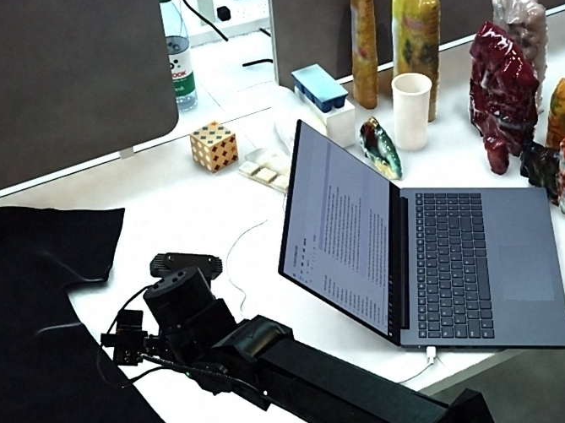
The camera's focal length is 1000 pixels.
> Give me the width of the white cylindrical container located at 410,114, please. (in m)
0.06 m.
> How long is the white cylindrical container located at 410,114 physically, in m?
0.13 m.
